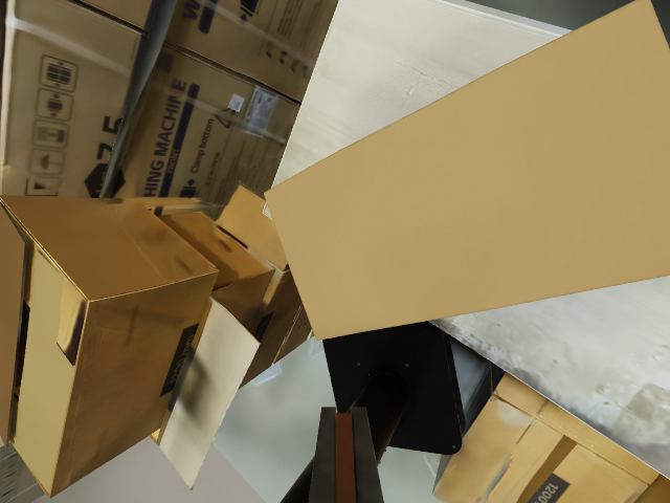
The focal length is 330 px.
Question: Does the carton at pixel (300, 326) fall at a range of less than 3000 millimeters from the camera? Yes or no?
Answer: yes

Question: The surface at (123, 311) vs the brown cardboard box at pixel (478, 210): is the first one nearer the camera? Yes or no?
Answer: no

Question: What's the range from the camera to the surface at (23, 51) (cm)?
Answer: 61.2

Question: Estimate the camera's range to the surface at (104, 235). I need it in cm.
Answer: 62.9

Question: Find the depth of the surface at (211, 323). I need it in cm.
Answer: 73.6

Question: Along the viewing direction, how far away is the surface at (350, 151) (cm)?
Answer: 51.0

